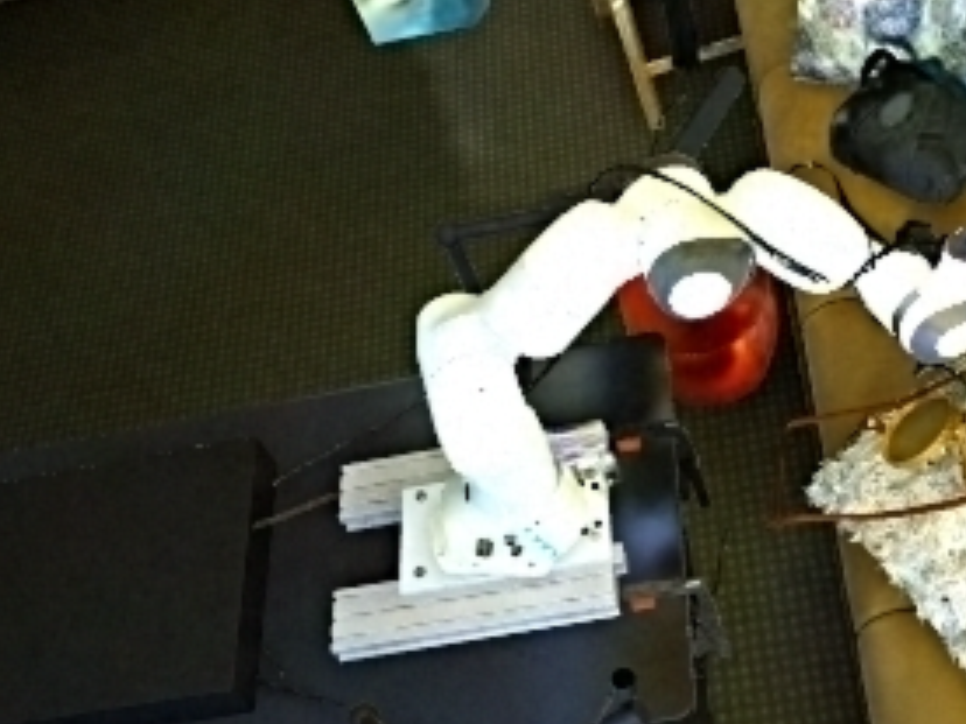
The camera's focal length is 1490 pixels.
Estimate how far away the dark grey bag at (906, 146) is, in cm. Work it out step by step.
Actual size ≈ 20.3 cm
Endpoints: (885, 185), (943, 84)
Size in pixels = √((943 − 885)² + (185 − 84)²) = 116 px
Distance from the camera = focal length × actual size ÷ size in pixels = 1490 × 20.3 ÷ 116 = 260.8 cm
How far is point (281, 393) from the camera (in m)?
3.322
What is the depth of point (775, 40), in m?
2.940
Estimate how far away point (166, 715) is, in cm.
202.5
